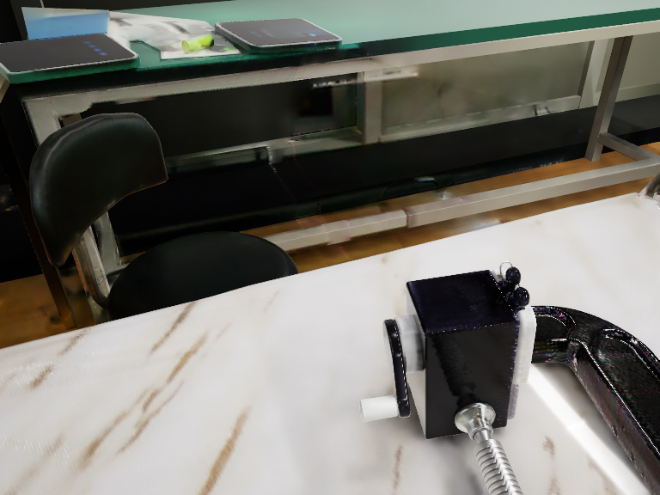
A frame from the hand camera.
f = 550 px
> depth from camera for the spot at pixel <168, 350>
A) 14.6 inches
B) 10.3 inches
A)
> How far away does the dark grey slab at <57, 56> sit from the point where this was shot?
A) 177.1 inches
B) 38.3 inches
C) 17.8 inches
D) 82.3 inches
B)
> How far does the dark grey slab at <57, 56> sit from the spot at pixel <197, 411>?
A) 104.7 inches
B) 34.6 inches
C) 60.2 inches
B)
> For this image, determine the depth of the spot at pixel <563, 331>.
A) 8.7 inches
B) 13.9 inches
B)
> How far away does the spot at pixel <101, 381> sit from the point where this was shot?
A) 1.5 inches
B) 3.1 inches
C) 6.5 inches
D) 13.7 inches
D)
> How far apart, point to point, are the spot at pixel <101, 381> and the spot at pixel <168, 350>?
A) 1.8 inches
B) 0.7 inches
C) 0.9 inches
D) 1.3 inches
A)
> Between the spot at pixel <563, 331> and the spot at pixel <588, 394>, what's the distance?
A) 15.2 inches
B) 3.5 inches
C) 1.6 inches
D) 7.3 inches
C)
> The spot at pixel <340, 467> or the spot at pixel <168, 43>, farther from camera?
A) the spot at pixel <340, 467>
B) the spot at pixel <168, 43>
B)
